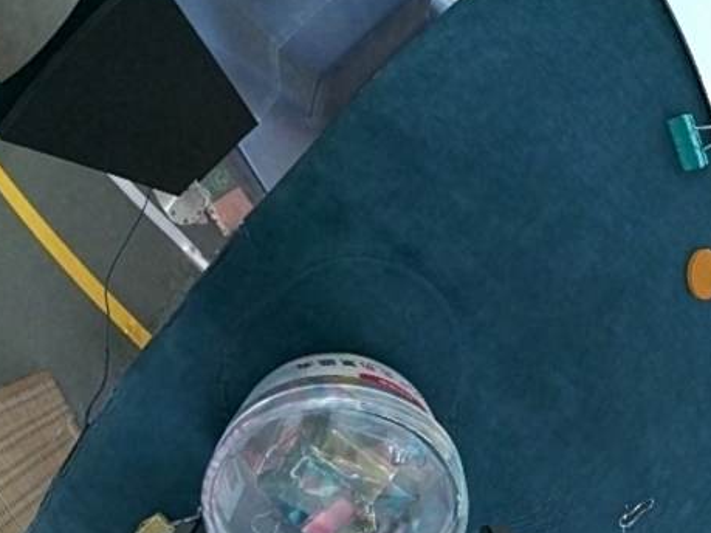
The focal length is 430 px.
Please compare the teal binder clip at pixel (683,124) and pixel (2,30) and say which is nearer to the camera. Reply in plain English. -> Looking at the teal binder clip at pixel (683,124) and pixel (2,30), the camera sits closer to pixel (2,30).
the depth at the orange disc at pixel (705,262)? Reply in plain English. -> Along the camera's viewing axis, the orange disc at pixel (705,262) is 0.200 metres out.
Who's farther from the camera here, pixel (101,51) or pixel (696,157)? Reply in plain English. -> Of pixel (101,51) and pixel (696,157), the more remote from the camera is pixel (101,51).
